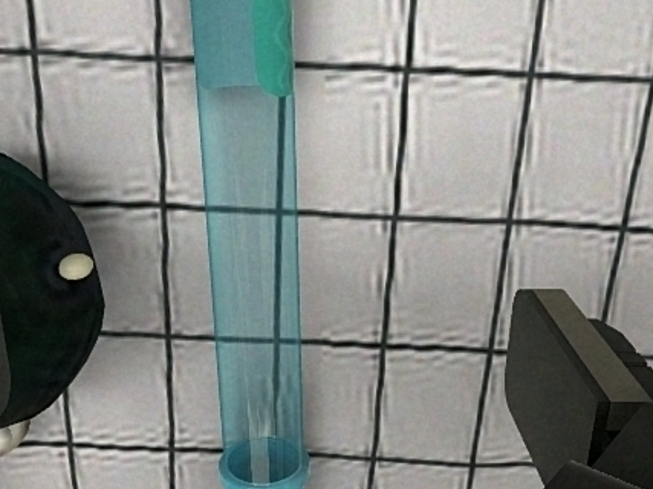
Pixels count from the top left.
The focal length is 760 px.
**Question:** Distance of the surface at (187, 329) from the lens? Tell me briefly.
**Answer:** About 27 centimeters.

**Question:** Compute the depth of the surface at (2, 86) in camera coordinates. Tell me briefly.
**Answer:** Roughly 24 centimeters.

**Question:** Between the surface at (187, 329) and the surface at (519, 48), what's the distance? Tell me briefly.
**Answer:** Somewhere around 14 centimeters.

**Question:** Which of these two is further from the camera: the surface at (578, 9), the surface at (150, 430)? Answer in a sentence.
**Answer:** The surface at (150, 430) is the more distant one.

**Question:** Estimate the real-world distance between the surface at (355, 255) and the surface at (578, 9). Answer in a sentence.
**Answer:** They're about 10 centimeters apart.

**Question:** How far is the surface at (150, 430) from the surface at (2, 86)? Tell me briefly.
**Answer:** Best guess: 13 centimeters.

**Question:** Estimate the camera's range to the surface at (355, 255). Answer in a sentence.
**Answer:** I'd say 26 centimeters.

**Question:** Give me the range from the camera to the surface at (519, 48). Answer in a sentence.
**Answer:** It's roughly 24 centimeters from the lens.

